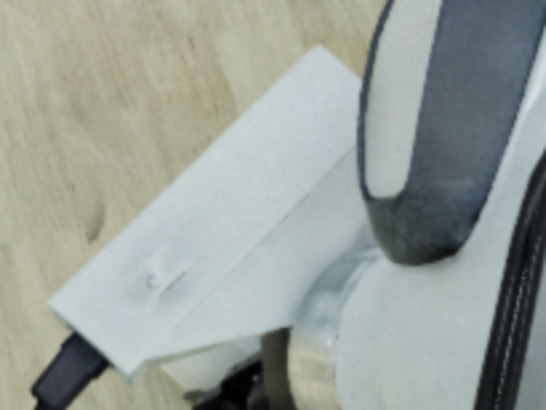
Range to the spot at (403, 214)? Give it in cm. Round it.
34
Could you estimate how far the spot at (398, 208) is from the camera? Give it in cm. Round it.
34
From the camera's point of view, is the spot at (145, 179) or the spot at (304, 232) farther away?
spot at (145, 179)
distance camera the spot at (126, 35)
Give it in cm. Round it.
77
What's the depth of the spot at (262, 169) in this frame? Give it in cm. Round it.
44
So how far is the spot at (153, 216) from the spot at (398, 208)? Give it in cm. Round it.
12
